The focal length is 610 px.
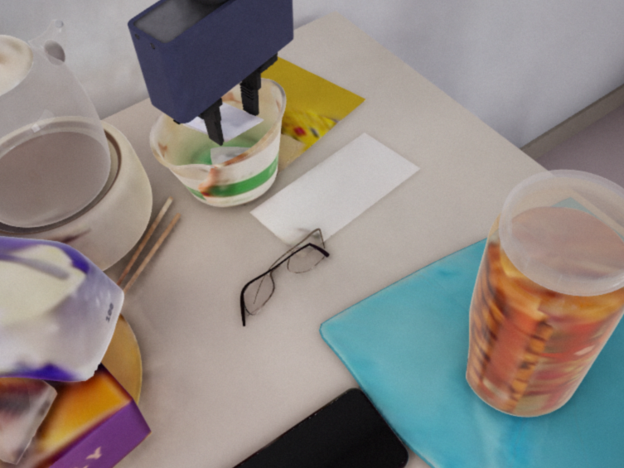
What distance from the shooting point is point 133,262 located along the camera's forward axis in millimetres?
645

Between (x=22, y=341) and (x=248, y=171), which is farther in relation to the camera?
(x=248, y=171)

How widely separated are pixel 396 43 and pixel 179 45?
66.2 cm

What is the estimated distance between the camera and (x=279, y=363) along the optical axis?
1.847 feet

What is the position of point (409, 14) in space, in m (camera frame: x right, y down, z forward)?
(0.164, -0.368, 1.016)

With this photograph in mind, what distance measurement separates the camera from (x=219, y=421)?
0.54 metres

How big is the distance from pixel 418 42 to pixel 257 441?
0.79 meters

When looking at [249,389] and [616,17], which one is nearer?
[249,389]

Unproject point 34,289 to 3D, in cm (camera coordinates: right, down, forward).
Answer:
(-19.7, 3.9, 43.8)

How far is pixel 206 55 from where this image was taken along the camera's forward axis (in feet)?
1.61

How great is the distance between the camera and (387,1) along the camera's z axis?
3.170ft

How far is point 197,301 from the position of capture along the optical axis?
610 mm

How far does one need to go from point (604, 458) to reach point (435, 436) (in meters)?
0.13

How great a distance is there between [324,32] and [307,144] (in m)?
0.22

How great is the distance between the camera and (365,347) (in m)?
0.56

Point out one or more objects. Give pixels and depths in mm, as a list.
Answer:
- black rimmed glasses (262, 291): 605 mm
- clear glass container (47, 128): 502 mm

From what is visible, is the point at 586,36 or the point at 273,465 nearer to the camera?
the point at 273,465

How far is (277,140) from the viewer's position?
644mm
